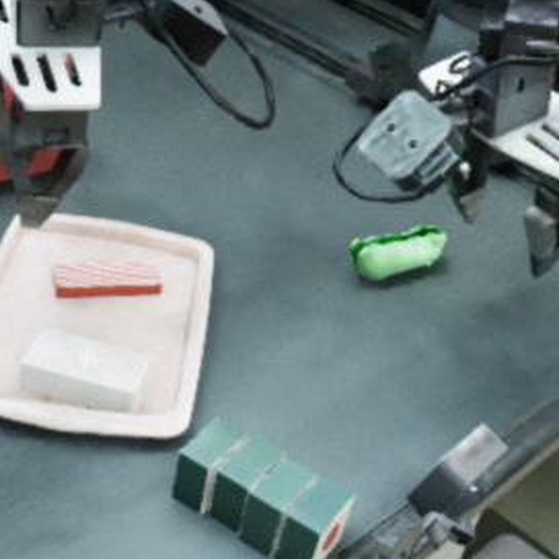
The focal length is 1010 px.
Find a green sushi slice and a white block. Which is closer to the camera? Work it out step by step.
Green sushi slice: pixel (233, 483), depth: about 53.4 cm
White block: pixel (60, 370), depth: about 59.4 cm
Comparison: 53.4 < 59.4
Closer to the camera: green sushi slice
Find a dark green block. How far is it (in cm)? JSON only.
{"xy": [296, 541], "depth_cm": 52.5}
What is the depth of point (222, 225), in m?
0.797
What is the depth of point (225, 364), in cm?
66.4
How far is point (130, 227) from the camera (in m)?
0.750
